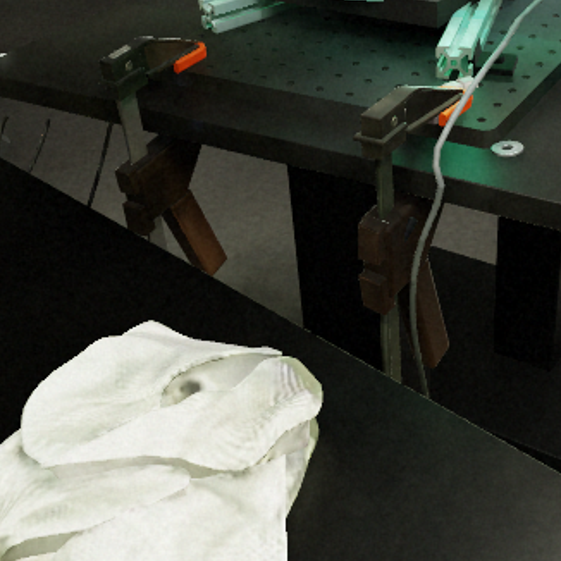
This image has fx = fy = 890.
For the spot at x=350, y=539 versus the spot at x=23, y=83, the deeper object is the spot at x=23, y=83.
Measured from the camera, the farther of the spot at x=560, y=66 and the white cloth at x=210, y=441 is the spot at x=560, y=66.
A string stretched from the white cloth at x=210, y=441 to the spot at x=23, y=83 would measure 408 mm.
